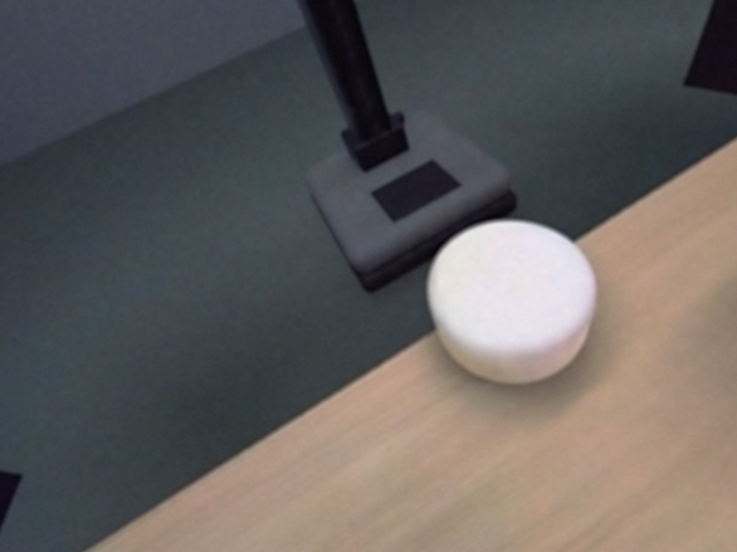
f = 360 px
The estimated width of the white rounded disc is 2.4 in.
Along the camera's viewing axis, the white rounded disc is 5.3 in out.
